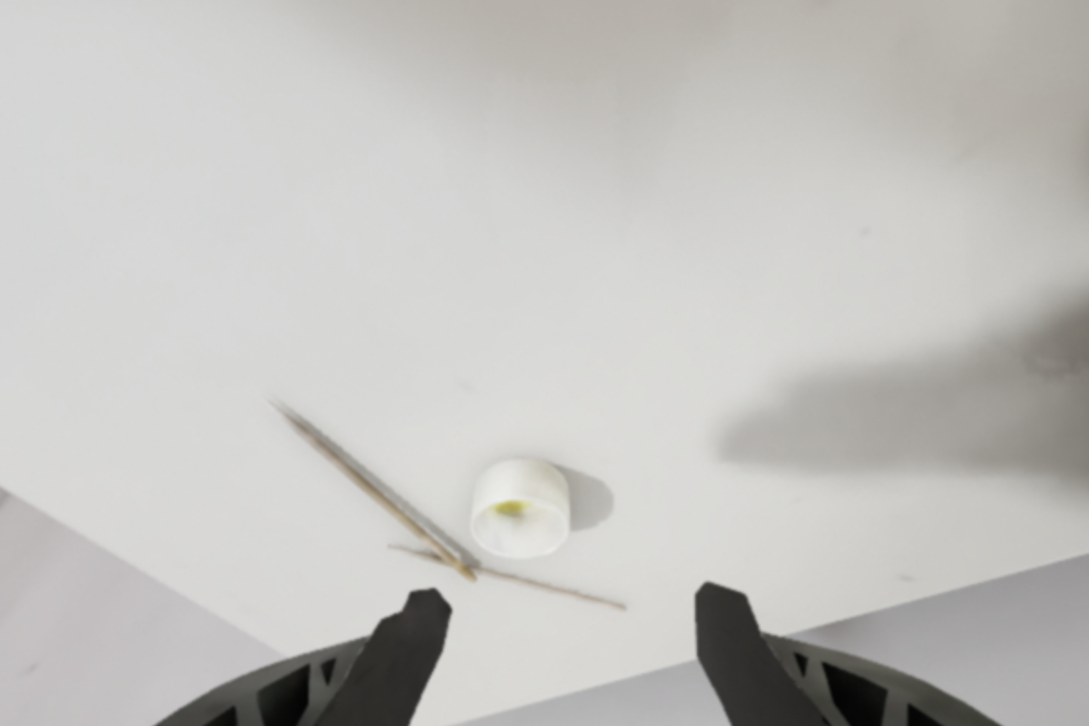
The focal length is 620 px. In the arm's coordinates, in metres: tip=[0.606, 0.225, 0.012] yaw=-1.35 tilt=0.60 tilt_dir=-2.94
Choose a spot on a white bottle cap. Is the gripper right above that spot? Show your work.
White bottle cap: at (532, 510)
Where the gripper would land: (552, 365)
Error right in the picture ≈ -0.008 m
Error up in the picture ≈ -0.062 m
Picture right, in the arm's axes = (cos(yaw), sin(yaw)) = (cos(-1.35), sin(-1.35)) = (0.219, -0.976)
Picture up, in the arm's axes = (-sin(yaw), cos(yaw)) = (0.976, 0.219)
Move = error right × picture right + error up × picture up = -0.008 × (0.219, -0.976) + (-0.062) × (0.976, 0.219) = (-0.062, -0.006) m
Target = tip + move = (0.606, 0.225) + (-0.062, -0.006) = (0.544, 0.219) m
Length of the move = √((-0.062)² + (-0.006)²) = 0.062 m
Lined up (within 0.02 m)? 0.062 ≥ 0.02, so no
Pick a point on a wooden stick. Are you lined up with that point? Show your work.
Wooden stick: at (429, 541)
Where the gripper would land: (552, 365)
Error right in the picture ≈ -0.044 m
Error up in the picture ≈ -0.073 m
Picture right, in the arm's axes = (cos(yaw), sin(yaw)) = (cos(-1.35), sin(-1.35)) = (0.219, -0.976)
Picture up, in the arm's axes = (-sin(yaw), cos(yaw)) = (0.976, 0.219)
Move = error right × picture right + error up × picture up = -0.044 × (0.219, -0.976) + (-0.073) × (0.976, 0.219) = (-0.081, 0.027) m
Target = tip + move = (0.606, 0.225) + (-0.081, 0.027) = (0.525, 0.252) m
Length of the move = √((-0.081)² + 0.027²) = 0.085 m
Lined up (within 0.02 m)? 0.085 ≥ 0.02, so no
